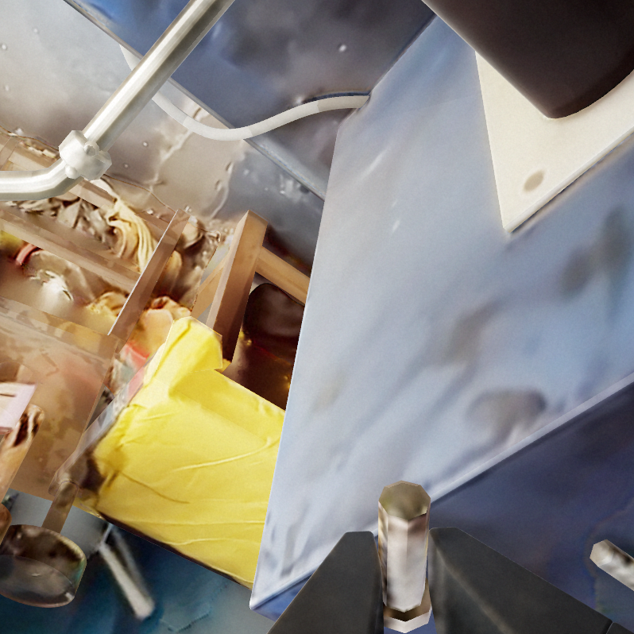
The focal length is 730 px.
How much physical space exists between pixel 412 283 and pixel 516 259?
0.040 m

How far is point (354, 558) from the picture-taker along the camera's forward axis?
0.299 feet

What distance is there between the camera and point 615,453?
122 millimetres

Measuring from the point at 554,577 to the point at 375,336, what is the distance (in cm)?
7.4

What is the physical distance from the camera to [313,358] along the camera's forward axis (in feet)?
0.728

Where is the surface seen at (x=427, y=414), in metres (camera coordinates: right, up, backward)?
(0.023, -0.020, -0.152)

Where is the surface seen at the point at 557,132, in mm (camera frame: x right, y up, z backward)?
(55, 42, -170)

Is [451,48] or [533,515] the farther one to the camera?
[451,48]

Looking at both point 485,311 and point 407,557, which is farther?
point 485,311

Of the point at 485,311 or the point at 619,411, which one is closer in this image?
the point at 619,411

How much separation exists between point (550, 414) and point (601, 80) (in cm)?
8.1

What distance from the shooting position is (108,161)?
0.552 ft

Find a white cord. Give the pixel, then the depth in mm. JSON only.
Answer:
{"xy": [288, 117], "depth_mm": 352}

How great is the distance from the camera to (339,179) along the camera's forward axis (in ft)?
1.020

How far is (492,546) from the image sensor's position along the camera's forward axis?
0.465ft

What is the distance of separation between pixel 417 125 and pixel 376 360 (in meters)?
0.114

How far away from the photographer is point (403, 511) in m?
0.092

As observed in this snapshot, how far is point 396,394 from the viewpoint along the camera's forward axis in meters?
0.167
